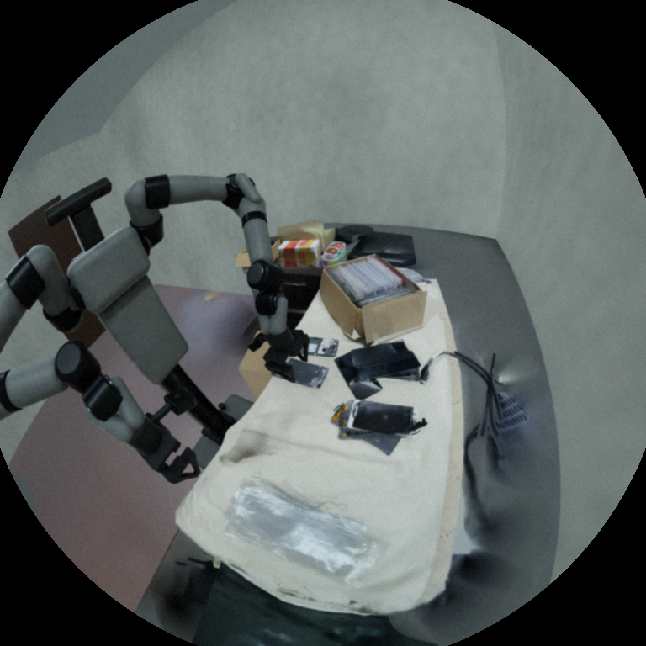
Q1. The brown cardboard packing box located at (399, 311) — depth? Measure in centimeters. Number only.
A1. 66

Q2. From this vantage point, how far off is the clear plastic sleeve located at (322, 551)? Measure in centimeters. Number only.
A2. 28

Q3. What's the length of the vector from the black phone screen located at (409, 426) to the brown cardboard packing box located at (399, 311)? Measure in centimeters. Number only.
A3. 33

